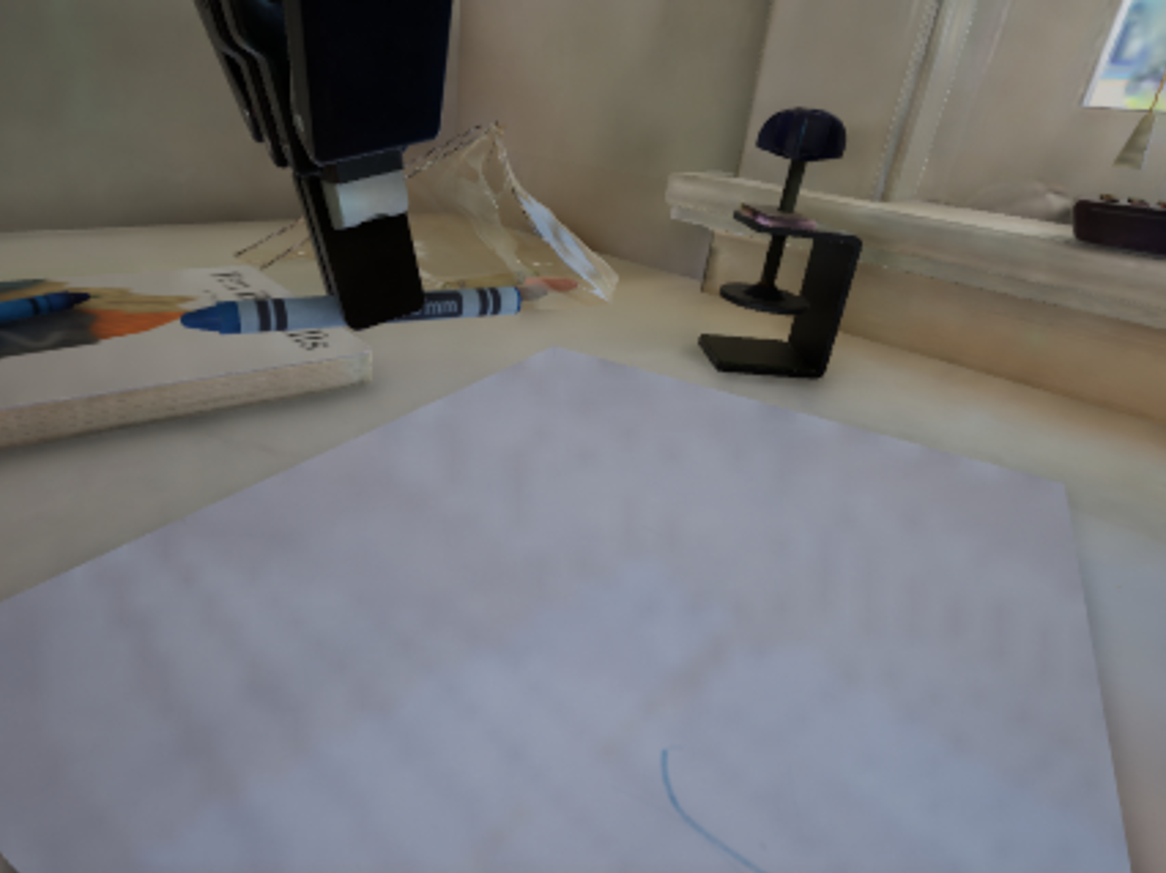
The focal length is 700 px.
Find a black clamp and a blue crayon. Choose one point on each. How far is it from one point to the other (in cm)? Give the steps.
Black clamp: at (814, 343), depth ≈ 35.2 cm
Blue crayon: at (296, 318), depth ≈ 17.6 cm
Offset in the image plane ≈ 20.3 cm
Depth offset = 35.2 − 17.6 = 17.6 cm
Straight-line distance = √(offset in the image plane² + depth offset²) = √(20.3² + 17.6²) = 26.9 cm
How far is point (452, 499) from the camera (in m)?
0.214
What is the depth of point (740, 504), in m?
0.225
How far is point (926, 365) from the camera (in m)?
0.384
